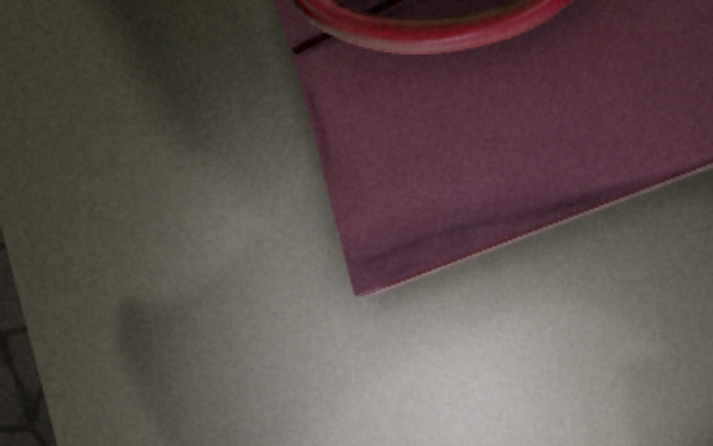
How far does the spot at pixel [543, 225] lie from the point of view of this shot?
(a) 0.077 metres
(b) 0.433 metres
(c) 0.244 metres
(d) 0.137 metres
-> c
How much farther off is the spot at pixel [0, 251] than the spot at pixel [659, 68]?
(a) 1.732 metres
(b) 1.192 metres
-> b
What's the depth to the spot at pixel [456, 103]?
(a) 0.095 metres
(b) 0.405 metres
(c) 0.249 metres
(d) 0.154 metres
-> c
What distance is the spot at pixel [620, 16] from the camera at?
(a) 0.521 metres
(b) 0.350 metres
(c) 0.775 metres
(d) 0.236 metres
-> d
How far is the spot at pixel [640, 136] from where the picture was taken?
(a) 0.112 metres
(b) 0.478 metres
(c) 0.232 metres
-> c
